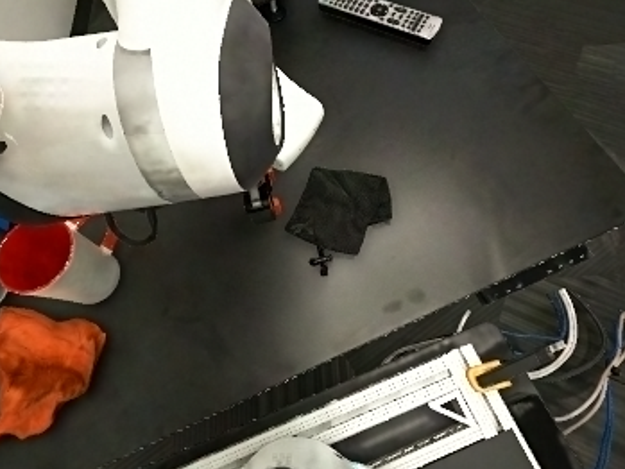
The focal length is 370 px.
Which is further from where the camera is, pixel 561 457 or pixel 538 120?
pixel 538 120

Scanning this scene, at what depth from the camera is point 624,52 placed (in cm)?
162.8

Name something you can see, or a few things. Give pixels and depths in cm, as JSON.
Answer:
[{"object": "black cloth bag", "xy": [326, 219], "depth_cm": 48.4}, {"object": "remote control", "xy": [427, 29], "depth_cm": 58.4}, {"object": "orange cloth", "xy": [38, 371], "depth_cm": 43.2}]

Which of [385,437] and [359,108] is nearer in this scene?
[385,437]

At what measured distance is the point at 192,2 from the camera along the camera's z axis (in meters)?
0.170

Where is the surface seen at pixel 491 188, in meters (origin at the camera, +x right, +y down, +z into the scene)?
(0.239, -0.061, 0.506)

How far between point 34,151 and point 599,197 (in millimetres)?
598

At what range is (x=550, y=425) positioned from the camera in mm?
400

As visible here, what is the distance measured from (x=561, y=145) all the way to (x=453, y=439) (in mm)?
412

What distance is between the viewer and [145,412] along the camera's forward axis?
1.397 ft

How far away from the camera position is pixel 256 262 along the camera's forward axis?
19.14 inches

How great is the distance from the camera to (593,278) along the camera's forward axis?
4.267ft

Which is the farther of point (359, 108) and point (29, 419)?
point (359, 108)

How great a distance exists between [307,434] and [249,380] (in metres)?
0.089

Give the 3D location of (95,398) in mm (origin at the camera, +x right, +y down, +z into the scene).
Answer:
(-267, 201, 434)

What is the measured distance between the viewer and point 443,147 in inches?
20.99

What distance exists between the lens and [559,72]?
1609 millimetres
